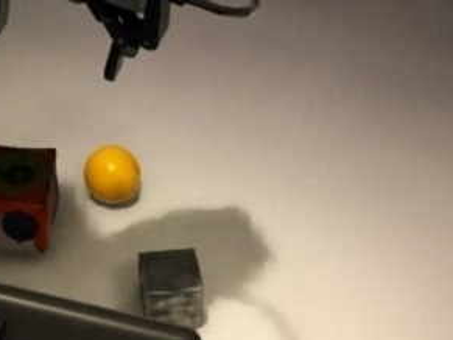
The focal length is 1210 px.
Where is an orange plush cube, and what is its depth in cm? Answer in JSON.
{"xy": [14, 206], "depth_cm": 116.5}
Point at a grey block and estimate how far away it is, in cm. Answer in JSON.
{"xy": [179, 301], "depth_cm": 113.1}
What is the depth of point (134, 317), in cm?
53.2
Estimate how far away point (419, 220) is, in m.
1.270
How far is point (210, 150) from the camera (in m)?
1.339
